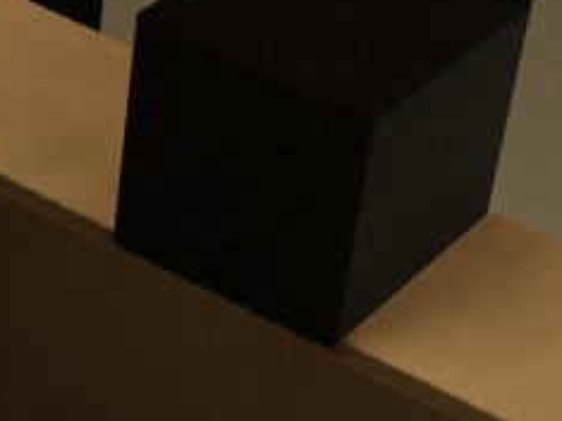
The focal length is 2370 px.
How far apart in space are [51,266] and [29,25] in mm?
140

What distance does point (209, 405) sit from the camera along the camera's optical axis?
85.3 centimetres

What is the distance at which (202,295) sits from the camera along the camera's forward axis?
83.1 cm

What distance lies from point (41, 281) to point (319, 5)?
15.2cm

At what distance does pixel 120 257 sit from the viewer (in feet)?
2.774

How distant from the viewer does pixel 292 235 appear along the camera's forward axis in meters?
0.796

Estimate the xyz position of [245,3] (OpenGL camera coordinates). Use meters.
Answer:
(-0.012, 0.070, -0.807)

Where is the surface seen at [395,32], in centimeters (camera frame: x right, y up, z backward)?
(3.9, 6.0, -80.4)

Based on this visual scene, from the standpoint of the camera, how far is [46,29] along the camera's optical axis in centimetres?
96.6

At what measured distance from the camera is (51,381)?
89.4cm

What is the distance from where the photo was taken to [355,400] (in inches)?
31.97

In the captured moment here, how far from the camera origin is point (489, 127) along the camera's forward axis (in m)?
0.853

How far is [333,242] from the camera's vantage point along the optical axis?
2.583ft

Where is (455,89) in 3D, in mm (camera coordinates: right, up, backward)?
(60, 41, -809)
